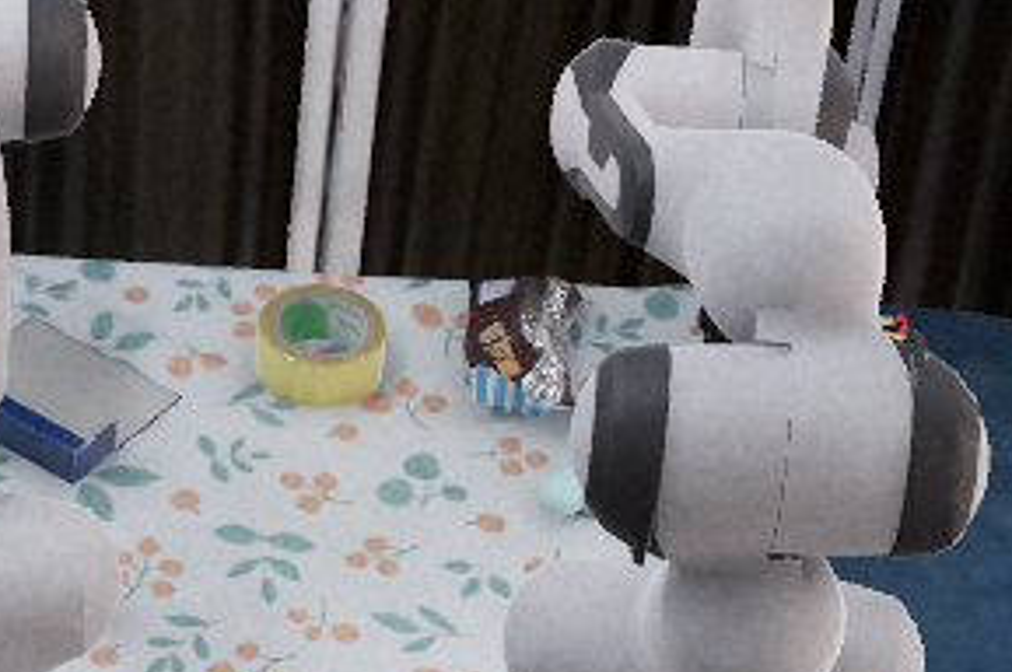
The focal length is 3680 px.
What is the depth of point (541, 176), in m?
3.33
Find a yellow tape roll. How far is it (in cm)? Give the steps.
Pixel: (348, 386)
Endpoints: (255, 346), (385, 346)
Span in pixels = 385 - 255 = 130 px
True span ~ 10.4 cm
Depth = focal length * true span / span in pixels = 3680 * 10.4 / 130 = 294.4 cm
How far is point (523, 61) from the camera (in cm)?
323.8
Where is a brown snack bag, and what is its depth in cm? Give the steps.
Pixel: (513, 337)
Endpoints: (466, 337), (566, 350)
Span in pixels = sqrt((566 - 466)**2 + (350 - 337)**2) = 101 px
True span ~ 8.3 cm
Depth = focal length * true span / span in pixels = 3680 * 8.3 / 101 = 302.4 cm
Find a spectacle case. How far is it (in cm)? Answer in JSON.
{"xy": [64, 397], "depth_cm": 297.4}
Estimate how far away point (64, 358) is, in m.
3.01
